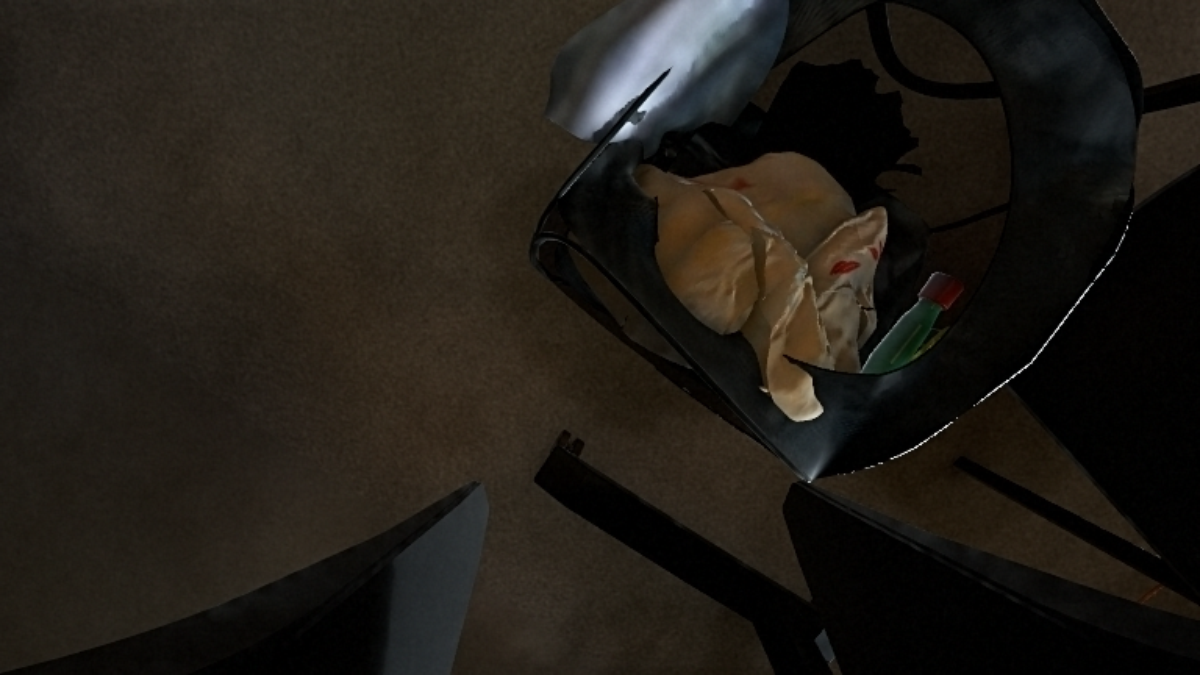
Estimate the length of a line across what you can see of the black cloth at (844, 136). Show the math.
Actual span ≈ 16.3 cm
Edges: (772, 104), (921, 171)
Span in the image = √((921 − 772)² + (171 − 104)²) = 163 px
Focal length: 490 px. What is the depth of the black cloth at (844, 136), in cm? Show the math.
Distance from the camera = focal length × actual span / span in the image = 490 × 16.3 / 163 = 49.0 cm
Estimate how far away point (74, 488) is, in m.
0.964
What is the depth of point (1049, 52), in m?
0.307
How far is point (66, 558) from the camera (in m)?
0.986
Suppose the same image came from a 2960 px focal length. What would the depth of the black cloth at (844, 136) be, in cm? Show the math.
Distance from the camera = focal length × actual span / span in the image = 2960 × 16.3 / 163 = 296.0 cm
